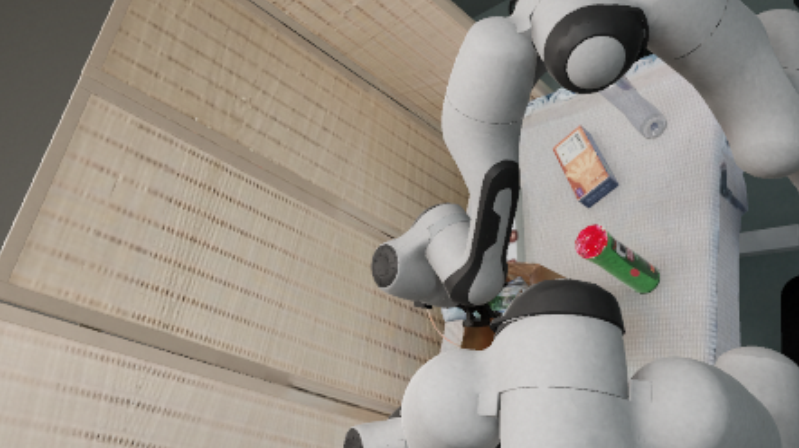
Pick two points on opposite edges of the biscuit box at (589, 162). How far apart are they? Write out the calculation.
Physical span ~ 10.1 cm
Edge pixels: (565, 177), (603, 155)
Span in the image = sqrt((603 - 565)**2 + (177 - 155)**2) = 44 px
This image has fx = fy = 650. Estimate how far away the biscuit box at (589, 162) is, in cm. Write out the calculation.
Distance from the camera = focal length * physical span / span in the image = 650 * 10.1 / 44 = 149.2 cm
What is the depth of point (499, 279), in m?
0.975
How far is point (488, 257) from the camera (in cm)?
93.9
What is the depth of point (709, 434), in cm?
51.7
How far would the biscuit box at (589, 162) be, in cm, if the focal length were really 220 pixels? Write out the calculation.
Distance from the camera = focal length * physical span / span in the image = 220 * 10.1 / 44 = 50.5 cm
